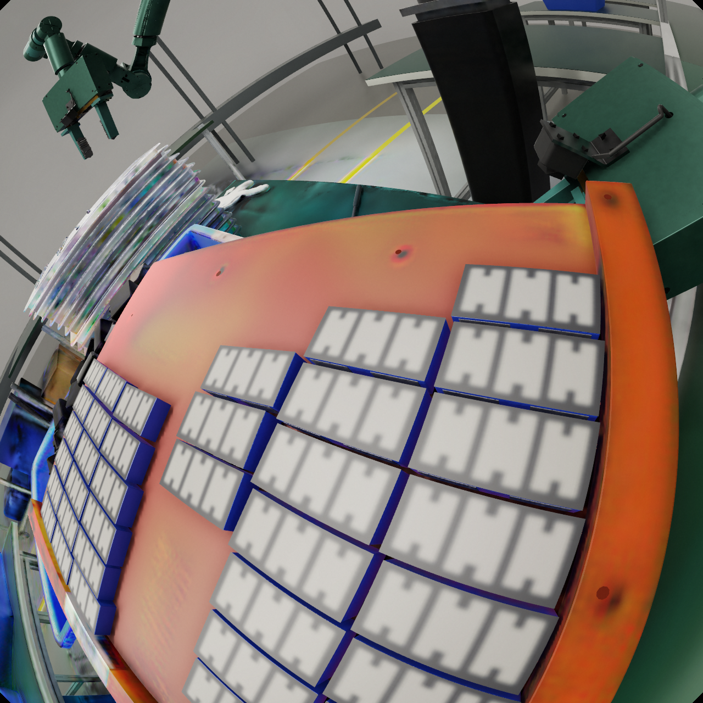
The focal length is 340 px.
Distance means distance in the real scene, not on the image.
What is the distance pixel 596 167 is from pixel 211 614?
258 mm

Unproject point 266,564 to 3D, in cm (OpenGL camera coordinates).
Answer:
(-2.3, -5.8, -7.8)

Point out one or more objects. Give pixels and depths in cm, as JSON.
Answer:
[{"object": "clear plastic tray", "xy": [135, 258], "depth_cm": 43.2}]

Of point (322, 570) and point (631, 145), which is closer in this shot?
point (322, 570)

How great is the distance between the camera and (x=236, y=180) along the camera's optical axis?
768 millimetres

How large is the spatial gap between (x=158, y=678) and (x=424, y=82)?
1.22m

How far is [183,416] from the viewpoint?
0.14 m

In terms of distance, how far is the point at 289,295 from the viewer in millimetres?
146

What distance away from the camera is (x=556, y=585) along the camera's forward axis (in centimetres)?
4.8

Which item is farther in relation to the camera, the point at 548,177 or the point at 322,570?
the point at 548,177

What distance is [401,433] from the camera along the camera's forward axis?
0.08 m

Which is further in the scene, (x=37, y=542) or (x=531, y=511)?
(x=37, y=542)

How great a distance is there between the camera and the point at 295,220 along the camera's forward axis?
0.50 m

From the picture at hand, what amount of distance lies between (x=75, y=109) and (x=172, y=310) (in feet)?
1.89

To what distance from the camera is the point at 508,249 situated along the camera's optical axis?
0.11 meters

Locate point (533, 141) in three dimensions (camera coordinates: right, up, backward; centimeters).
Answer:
(31.8, 36.8, -45.1)

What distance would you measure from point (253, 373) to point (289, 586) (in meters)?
0.07

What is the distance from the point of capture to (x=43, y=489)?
0.35m
